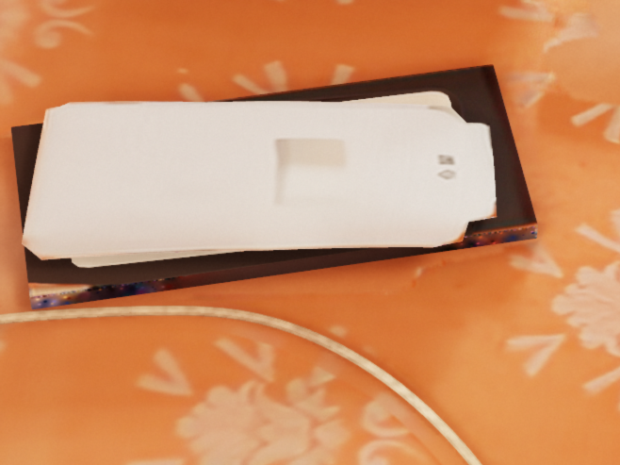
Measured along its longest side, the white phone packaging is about 18.8 centimetres.
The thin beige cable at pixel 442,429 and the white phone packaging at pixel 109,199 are 16.8 centimetres apart.
